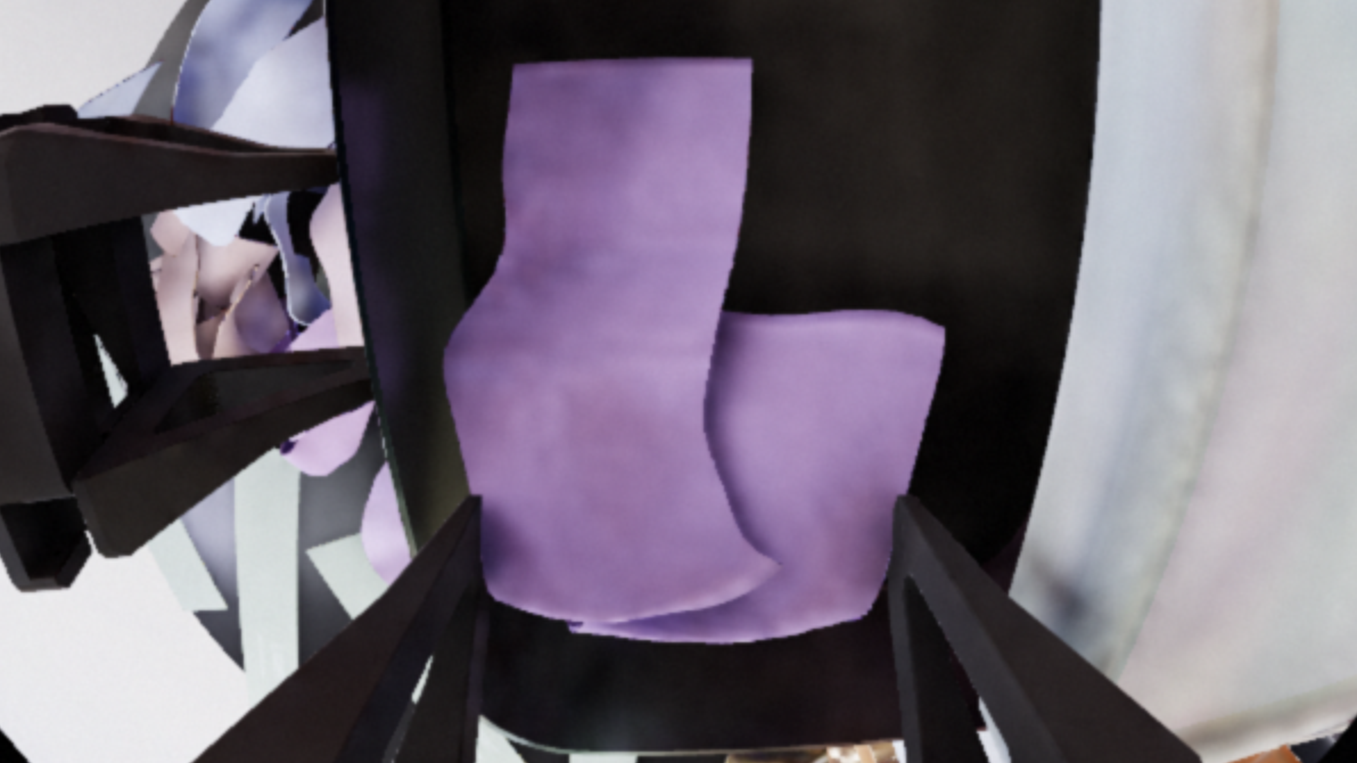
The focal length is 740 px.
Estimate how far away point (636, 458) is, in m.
0.134
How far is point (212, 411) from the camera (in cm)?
15.9
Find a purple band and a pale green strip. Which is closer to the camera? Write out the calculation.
Purple band: pixel (629, 440), depth: about 13.4 cm
Pale green strip: pixel (187, 568), depth: about 46.4 cm
Depths: 13.4 < 46.4
Closer: purple band
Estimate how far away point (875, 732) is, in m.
0.160
